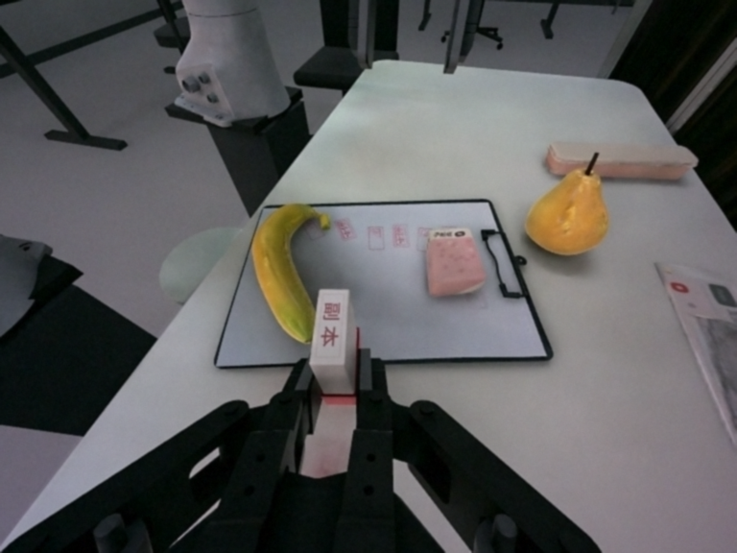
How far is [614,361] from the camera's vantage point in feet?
0.837

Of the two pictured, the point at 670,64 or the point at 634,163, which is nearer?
the point at 634,163

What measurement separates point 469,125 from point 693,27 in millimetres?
604

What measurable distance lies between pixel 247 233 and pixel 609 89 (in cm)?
78.9

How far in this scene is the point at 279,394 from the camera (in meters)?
0.110

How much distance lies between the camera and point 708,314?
0.279 meters

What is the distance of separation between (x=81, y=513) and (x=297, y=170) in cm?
43.0

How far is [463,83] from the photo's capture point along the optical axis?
622 millimetres

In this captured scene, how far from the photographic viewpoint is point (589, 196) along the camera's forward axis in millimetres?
275

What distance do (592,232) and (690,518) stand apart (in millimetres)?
230

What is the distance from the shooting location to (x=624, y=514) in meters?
0.193

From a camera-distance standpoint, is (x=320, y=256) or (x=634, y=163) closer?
(x=320, y=256)

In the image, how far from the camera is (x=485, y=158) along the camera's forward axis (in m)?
0.447

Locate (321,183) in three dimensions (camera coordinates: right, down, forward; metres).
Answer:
(-0.069, -0.137, 0.413)

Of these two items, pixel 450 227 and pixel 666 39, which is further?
pixel 666 39

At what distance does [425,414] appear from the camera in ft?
0.322

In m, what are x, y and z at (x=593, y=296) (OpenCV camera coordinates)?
(0.239, 0.021, 0.296)
